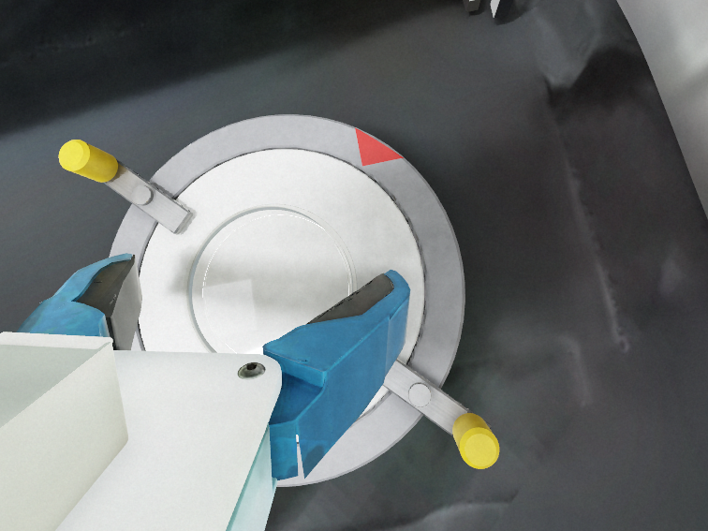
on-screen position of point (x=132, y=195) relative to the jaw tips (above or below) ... Above
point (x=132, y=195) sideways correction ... Left by 9cm
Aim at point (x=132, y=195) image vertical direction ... Up
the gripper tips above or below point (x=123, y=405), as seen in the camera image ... Above
